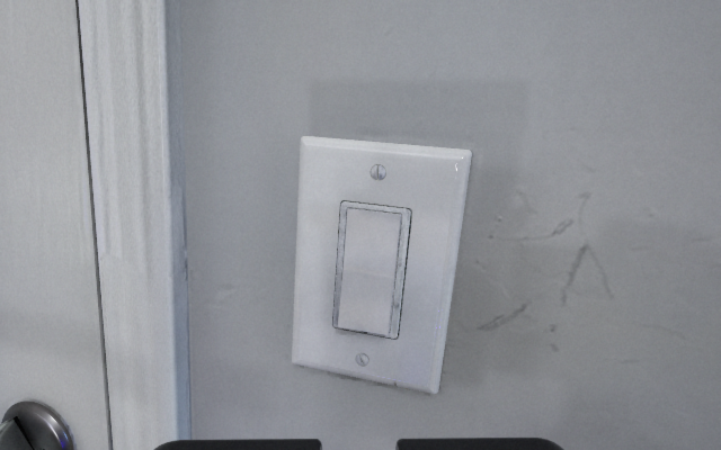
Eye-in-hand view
Input: Say the depth of the spot at pixel 631,381. Give it in inches. Tell me briefly.
Output: It's about 7.2 in away.
Input: Say the depth of the spot at pixel 675,213. Give it in inches. Tell me briefly.
Output: It's about 6.5 in away.
Input: Say the depth of the light switch rocker @ 362,242. Give it in inches. Tell me briefly.
Output: It's about 7.5 in away.
Input: Say the depth of the spot at pixel 221,154. Give it in inches. Tell me briefly.
Output: It's about 8.2 in away.
